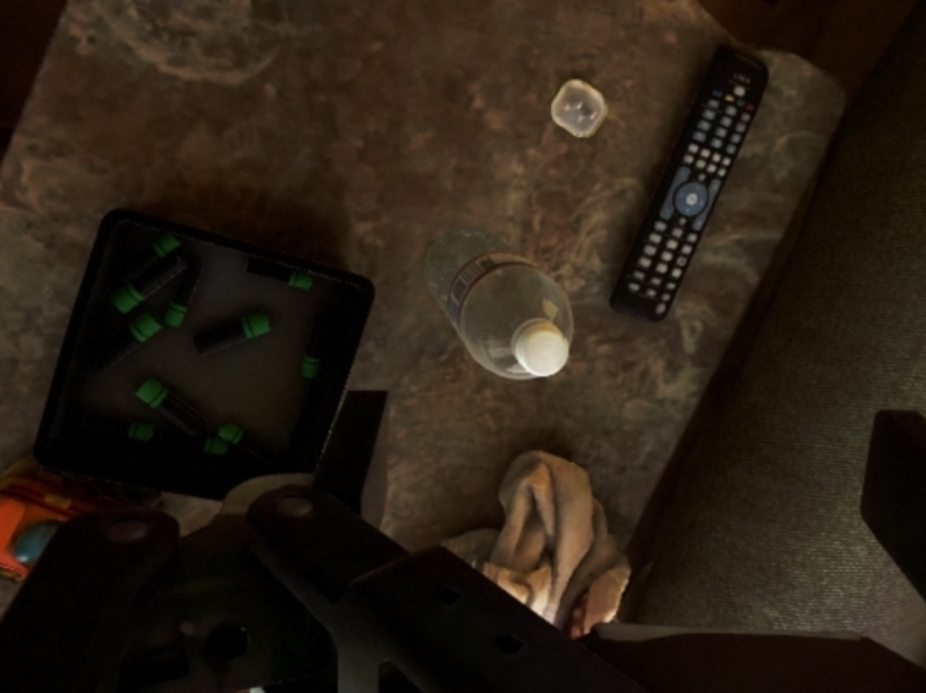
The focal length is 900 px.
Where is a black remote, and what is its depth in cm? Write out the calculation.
Pixel: (652, 266)
Opposite edges: (633, 318), (748, 51)
Apparent span = √((748 - 633)² + (318 - 51)²) = 291 px
Actual span ≈ 21.1 cm
Distance from the camera = focal length · actual span / apparent span = 900 · 21.1 / 291 = 65.3 cm
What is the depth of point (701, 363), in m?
0.721
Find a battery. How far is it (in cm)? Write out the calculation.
Pixel: (252, 328)
Opposite edges: (195, 346), (269, 319)
Apparent span = √((269 - 195)² + (346 - 319)²) = 79 px
Actual span ≈ 5.0 cm
Distance from the camera = focal length · actual span / apparent span = 900 · 5.0 / 79 = 57.0 cm
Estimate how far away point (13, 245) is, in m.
0.568
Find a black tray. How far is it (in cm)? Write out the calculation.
Pixel: (291, 419)
Opposite edges: (169, 492), (241, 239)
Apparent span = √((241 - 169)² + (492 - 239)²) = 263 px
Actual span ≈ 17.3 cm
Distance from the camera = focal length · actual span / apparent span = 900 · 17.3 / 263 = 59.2 cm
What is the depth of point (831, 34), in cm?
107.6
